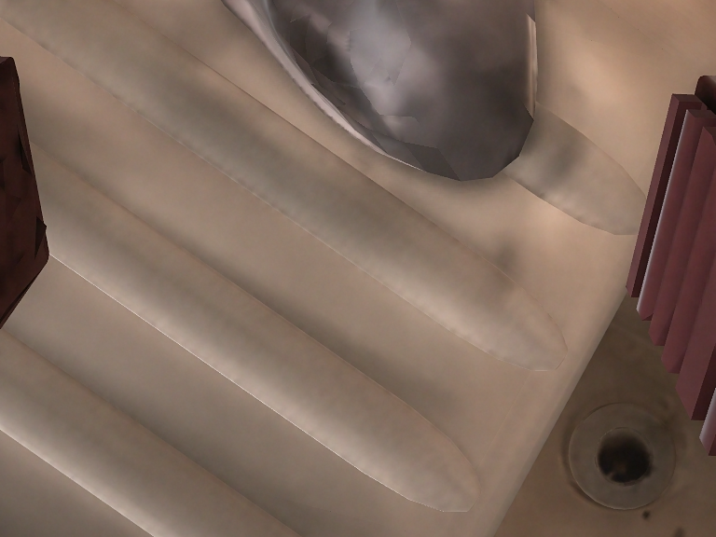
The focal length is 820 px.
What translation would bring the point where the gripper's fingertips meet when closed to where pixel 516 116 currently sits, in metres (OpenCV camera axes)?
(0.025, -0.014, 0.043)

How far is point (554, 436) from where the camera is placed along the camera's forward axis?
39.0cm

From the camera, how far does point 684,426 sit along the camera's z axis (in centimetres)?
39.1

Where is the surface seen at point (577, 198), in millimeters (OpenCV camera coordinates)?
(35, -11, 129)

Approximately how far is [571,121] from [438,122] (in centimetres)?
2.7

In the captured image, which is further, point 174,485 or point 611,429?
point 611,429

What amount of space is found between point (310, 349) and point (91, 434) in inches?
1.38

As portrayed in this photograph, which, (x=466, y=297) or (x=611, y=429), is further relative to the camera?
(x=611, y=429)

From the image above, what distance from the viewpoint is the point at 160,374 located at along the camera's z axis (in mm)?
127

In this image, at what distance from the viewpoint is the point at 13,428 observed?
4.82 inches

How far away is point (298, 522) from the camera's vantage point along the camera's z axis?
12.6 centimetres

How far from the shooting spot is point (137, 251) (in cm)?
12.4

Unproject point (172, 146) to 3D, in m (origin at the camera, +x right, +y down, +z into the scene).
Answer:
(-0.029, -0.019, 0.129)

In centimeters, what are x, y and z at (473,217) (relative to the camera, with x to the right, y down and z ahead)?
(1.8, -0.8, 13.1)

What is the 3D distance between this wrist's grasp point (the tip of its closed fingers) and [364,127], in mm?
45

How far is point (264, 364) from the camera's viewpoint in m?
0.12

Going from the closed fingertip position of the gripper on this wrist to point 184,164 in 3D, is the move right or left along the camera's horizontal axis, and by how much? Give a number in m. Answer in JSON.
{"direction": "left", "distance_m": 0.026}

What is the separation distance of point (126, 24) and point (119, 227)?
0.104ft

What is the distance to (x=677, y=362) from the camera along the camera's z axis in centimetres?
6.9

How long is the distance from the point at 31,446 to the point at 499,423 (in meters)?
0.07

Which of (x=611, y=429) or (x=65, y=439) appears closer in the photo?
(x=65, y=439)

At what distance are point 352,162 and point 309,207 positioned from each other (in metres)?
0.01

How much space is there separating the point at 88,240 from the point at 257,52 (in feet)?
0.13

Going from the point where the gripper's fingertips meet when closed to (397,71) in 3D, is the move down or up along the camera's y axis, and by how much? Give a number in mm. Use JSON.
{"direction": "up", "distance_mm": 19}

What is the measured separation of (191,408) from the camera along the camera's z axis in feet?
0.42
